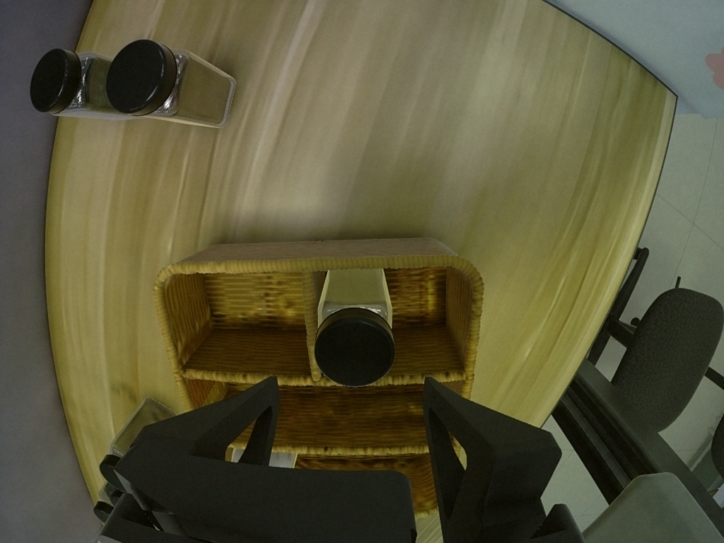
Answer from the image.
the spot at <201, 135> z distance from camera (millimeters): 246
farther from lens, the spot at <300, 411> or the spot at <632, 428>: spot at <632, 428>
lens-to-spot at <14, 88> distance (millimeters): 162
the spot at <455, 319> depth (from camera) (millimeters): 248
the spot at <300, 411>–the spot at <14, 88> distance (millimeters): 391
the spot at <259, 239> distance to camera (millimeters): 273
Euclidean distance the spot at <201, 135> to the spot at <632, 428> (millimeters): 667
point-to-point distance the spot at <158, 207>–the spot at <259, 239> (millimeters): 99
